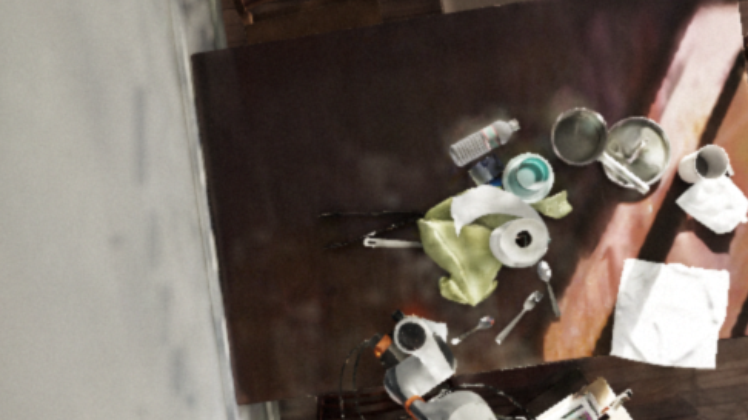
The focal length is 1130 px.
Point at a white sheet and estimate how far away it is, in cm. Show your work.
Position in the image: (673, 311)
Edge pixels: (615, 308), (723, 321)
Size in the image = √((723 − 615)² + (321 − 308)²) = 109 px
Actual size ≈ 29.4 cm
Depth = focal length × actual size ÷ size in the image = 1130 × 29.4 ÷ 109 = 304.8 cm
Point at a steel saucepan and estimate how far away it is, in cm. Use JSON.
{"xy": [582, 130], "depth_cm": 311.7}
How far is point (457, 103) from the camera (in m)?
3.134
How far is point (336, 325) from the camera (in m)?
3.188
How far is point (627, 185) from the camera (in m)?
3.115
